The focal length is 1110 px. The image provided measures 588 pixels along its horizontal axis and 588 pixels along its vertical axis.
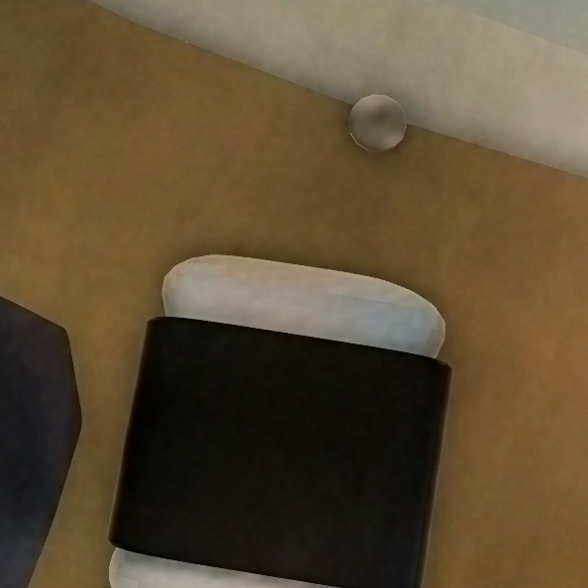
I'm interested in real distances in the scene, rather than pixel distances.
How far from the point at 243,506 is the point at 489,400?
40 mm

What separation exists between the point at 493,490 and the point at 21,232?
63 mm

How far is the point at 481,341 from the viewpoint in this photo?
12.9cm

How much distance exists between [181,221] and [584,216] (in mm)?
48

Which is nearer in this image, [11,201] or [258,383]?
[258,383]

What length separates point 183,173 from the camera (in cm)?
13.2

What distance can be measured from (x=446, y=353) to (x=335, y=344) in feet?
0.099

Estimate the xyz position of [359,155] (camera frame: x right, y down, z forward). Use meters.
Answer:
(0.008, -0.016, 0.132)

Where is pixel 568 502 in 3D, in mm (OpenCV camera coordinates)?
(32, 24, 126)

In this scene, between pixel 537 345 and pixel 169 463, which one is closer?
pixel 169 463

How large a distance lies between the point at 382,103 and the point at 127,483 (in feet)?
0.183

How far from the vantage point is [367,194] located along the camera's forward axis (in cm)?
13.1

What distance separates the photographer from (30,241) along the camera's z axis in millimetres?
131

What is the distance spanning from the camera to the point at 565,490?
0.414 ft

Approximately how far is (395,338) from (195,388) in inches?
0.75

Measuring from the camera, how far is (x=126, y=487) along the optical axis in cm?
10.2

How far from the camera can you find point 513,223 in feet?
0.429

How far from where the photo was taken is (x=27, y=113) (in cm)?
13.3

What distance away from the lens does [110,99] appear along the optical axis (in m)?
0.133

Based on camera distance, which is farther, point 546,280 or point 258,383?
point 546,280

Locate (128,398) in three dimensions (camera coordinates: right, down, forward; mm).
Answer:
(-19, 12, 128)
